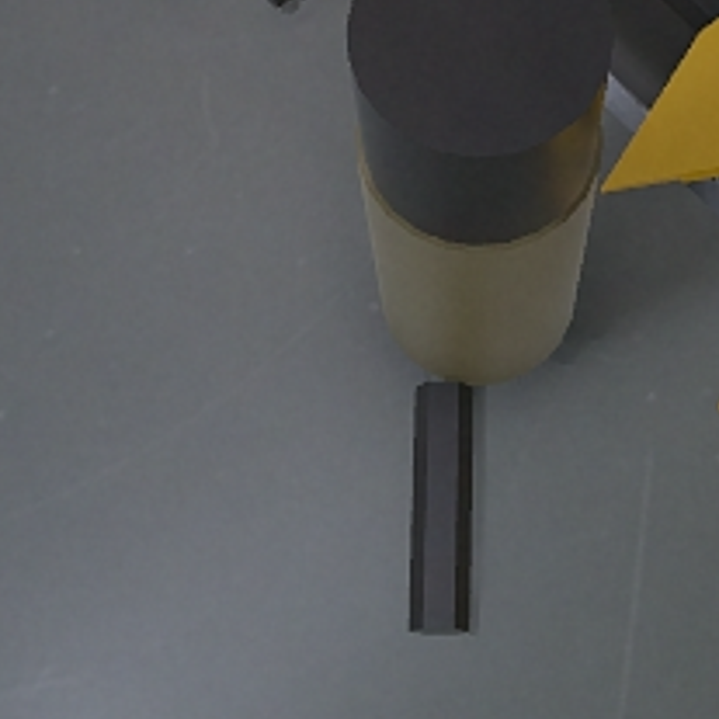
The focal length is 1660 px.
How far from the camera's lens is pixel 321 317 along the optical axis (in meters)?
0.29

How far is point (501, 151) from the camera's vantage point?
7.50 inches

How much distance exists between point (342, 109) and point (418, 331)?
0.06 meters

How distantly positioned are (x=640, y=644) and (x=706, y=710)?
0.048ft

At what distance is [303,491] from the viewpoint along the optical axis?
28.6cm

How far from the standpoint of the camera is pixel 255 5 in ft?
1.02

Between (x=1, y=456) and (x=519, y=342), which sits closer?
(x=519, y=342)

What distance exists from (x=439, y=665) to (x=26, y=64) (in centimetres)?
13.3

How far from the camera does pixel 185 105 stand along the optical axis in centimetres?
30.7

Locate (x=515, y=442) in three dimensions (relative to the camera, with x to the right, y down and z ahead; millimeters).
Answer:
(27, 14, 286)

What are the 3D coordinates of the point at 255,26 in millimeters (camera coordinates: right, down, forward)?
(-20, -62, 310)

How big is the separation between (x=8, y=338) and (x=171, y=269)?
0.100 feet

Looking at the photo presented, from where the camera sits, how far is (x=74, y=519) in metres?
0.29

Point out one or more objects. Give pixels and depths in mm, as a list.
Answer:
- small jar (505, 67): 193 mm

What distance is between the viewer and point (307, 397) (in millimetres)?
290

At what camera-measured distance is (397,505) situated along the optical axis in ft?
0.93
